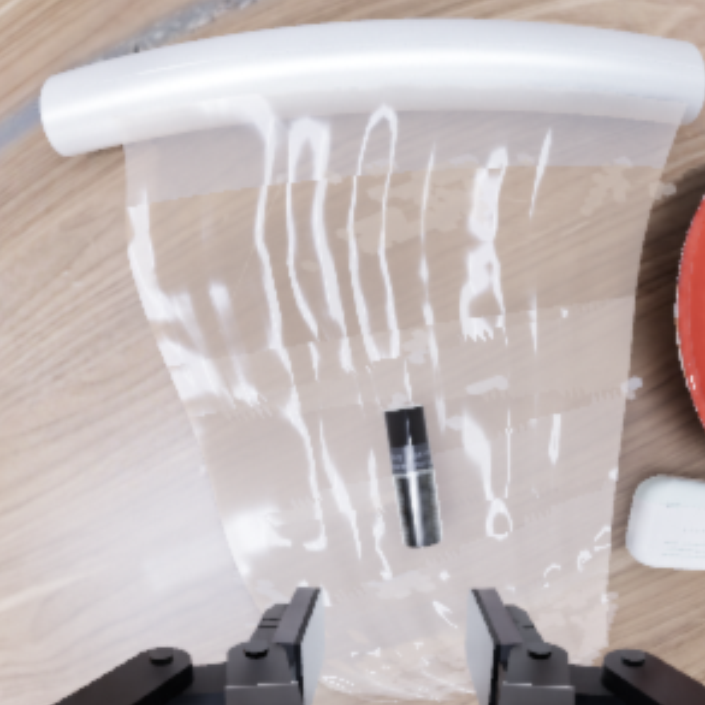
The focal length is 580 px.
<question>How far is the small black cylinder @ (x=422, y=482) to the white earbud case @ (x=679, y=520)?
A. 12.5 cm
B. 23.9 cm</question>
<answer>A</answer>
<question>The white earbud case @ (x=679, y=520) or pixel (x=268, y=25): which one is nearer the camera?
A. pixel (x=268, y=25)
B. the white earbud case @ (x=679, y=520)</question>
<answer>B</answer>
<question>How far is it from pixel (x=670, y=422) over to the cling film roll @ (x=70, y=119)?
A. 32.0 cm
B. 129.9 cm
C. 64.5 cm</question>
<answer>A</answer>
<question>How distant is pixel (x=111, y=265) from pixel (x=131, y=61)?
A. 10.1 cm
B. 14.5 cm</question>
<answer>A</answer>
